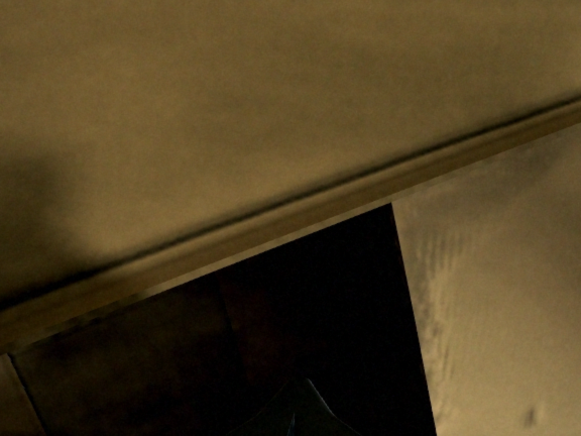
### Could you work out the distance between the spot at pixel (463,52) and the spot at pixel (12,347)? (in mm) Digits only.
119

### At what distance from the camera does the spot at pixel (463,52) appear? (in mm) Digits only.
162

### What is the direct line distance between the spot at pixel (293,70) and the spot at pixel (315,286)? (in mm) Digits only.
369

